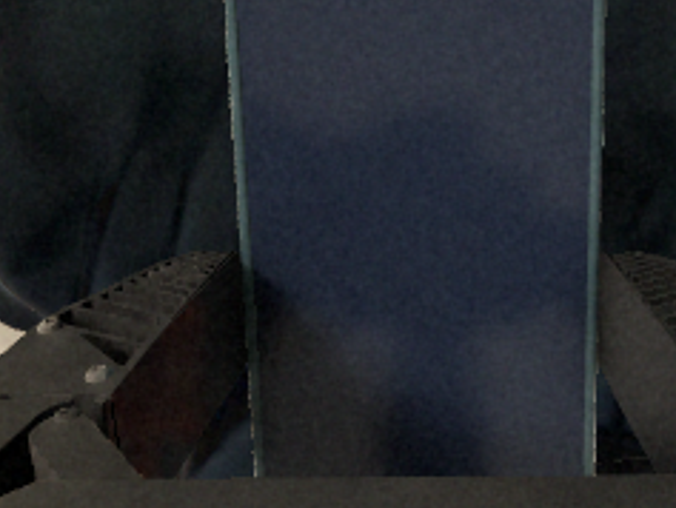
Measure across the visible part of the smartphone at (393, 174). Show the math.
Physical size ≈ 7.8 cm
Opposite edges: (237, 174), (601, 174)
Size in the image = 601 − 237 = 364 px
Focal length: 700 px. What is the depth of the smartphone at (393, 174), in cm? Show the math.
Distance from the camera = focal length × physical size / size in the image = 700 × 7.8 / 364 = 15.0 cm
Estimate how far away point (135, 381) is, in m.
0.107
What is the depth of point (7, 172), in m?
0.224
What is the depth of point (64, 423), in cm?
9.2
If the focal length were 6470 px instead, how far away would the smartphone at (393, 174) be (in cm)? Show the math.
Distance from the camera = focal length × physical size / size in the image = 6470 × 7.8 / 364 = 138.6 cm
